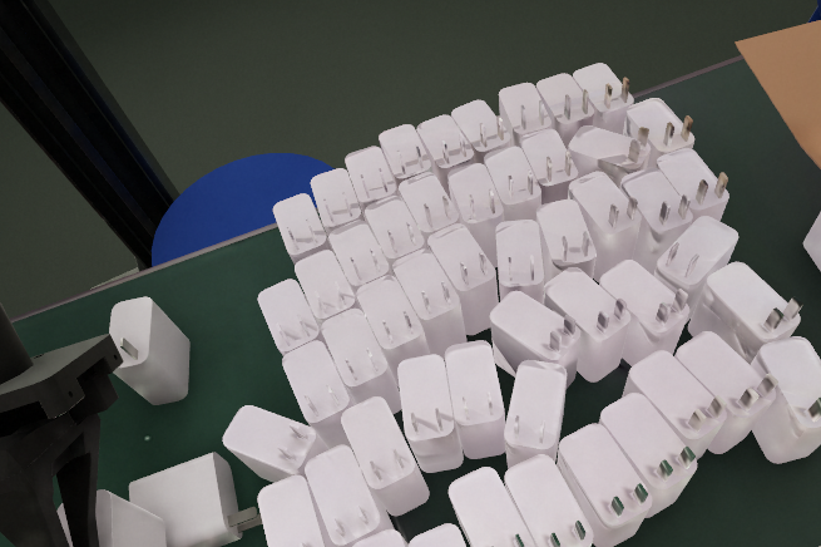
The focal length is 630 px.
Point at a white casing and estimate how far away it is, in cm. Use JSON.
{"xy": [438, 452], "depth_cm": 34.8}
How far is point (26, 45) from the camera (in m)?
0.721
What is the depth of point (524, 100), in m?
0.448
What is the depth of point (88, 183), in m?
0.864
